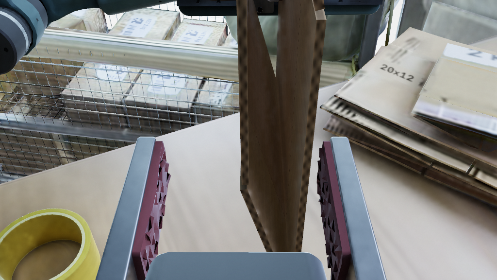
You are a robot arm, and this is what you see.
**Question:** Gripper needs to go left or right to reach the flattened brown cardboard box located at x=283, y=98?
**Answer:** I'd say right.

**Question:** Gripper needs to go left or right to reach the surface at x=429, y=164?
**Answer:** I'd say right.

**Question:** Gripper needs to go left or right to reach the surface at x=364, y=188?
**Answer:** I'd say right.

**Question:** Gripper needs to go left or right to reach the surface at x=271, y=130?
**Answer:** I'd say right.

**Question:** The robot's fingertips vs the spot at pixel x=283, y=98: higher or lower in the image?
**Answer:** The robot's fingertips are lower in the image.

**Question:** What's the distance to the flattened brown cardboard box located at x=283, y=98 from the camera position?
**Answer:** About 11.4 inches.

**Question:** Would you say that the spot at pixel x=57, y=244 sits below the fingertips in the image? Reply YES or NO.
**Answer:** YES.

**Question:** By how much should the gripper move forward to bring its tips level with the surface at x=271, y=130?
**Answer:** Looks like 4.4 inches.

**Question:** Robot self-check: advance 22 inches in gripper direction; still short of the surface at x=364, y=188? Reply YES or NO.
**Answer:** NO

